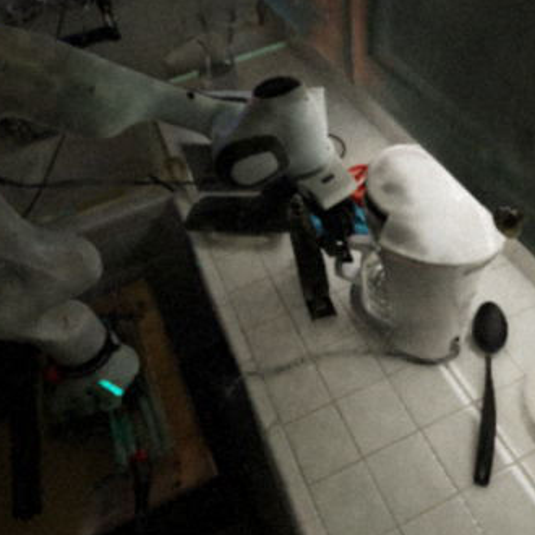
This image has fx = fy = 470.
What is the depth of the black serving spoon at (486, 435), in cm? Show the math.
Physical size ≈ 18.0 cm
Edges: (481, 486), (492, 376)
Apparent size = √((492 − 481)² + (486 − 376)²) = 111 px
Distance from the camera = focal length × physical size / apparent size = 470 × 18.0 / 111 = 76.2 cm
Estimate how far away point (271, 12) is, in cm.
173.1
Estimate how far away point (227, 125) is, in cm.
70.3
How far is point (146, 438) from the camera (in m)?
1.005
